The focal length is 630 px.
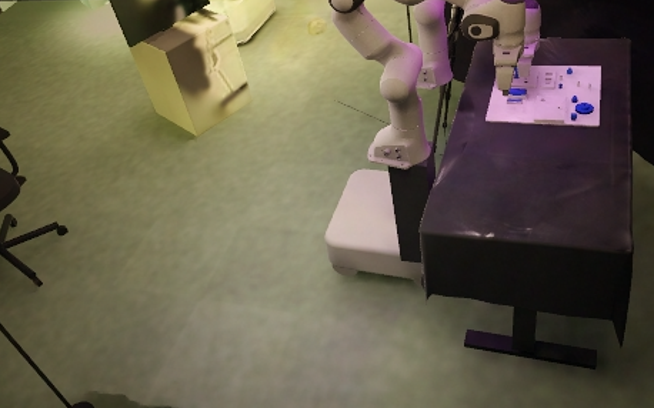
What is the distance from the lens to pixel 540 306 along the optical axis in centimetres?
200.0

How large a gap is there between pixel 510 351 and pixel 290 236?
3.947 feet

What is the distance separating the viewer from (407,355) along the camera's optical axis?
2497 mm

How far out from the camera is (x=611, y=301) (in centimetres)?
189.8

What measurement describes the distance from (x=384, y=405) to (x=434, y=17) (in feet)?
4.763

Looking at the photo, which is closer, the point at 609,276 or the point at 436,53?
the point at 609,276

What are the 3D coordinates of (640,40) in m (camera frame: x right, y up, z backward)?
(1.390, 0.725, -2.785)

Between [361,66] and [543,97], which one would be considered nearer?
[543,97]

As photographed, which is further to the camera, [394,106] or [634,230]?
[634,230]

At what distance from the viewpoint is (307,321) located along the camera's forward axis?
2.706 metres

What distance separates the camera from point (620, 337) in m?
1.988

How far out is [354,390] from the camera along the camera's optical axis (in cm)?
242.5

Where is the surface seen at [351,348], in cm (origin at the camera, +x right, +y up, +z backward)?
(10.2, -59.4, -256.6)

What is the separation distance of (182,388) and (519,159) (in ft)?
5.262

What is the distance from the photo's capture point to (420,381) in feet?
7.888

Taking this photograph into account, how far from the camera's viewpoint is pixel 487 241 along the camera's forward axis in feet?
6.231

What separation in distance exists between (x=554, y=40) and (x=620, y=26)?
442 millimetres
